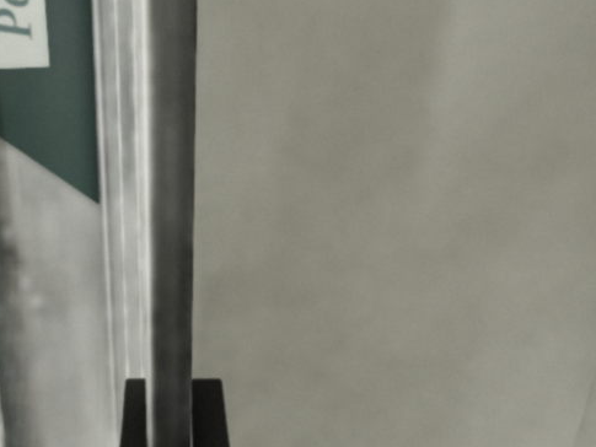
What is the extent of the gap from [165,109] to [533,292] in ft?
0.765

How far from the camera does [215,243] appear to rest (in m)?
0.198

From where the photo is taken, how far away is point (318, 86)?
7.61 inches

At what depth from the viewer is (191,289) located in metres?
0.082

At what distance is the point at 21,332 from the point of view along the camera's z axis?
13.5 cm

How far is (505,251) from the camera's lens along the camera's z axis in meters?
0.252

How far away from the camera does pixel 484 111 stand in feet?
0.735

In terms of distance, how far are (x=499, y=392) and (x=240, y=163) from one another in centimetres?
17.4

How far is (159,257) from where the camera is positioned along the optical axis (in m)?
0.077

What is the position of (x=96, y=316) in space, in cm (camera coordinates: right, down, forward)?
(-5.9, 2.7, 14.6)

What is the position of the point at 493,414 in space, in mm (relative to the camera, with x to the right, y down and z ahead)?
(87, 90, 284)

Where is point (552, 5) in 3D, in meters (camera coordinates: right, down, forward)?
(0.089, -0.081, 0.220)

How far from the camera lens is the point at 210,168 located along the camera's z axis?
0.614ft

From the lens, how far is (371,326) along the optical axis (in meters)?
0.239

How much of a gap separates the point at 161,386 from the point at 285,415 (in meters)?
0.163

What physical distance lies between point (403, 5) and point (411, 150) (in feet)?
0.174

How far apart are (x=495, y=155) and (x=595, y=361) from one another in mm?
128

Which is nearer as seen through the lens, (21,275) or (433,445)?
(21,275)

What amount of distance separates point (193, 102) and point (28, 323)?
0.321 feet
